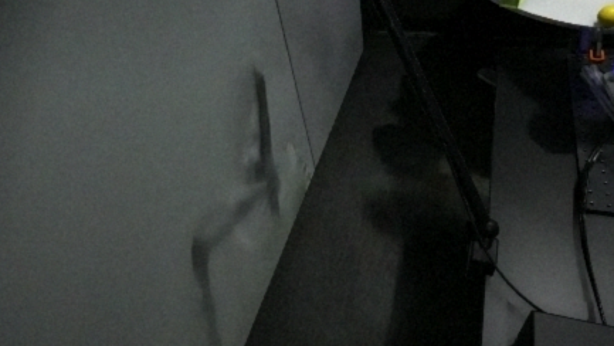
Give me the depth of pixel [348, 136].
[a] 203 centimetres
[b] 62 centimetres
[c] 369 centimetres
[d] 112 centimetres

a

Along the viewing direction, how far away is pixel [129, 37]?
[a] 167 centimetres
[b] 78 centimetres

b

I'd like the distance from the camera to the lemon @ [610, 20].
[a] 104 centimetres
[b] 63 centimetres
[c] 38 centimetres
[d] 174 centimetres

a

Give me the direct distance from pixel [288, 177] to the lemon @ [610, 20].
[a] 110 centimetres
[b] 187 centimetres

a

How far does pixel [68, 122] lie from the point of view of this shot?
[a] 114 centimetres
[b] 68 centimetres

b

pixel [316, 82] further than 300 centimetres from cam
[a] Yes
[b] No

b

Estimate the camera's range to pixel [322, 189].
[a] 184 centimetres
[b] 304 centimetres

a

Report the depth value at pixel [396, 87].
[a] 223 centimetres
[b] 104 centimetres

a

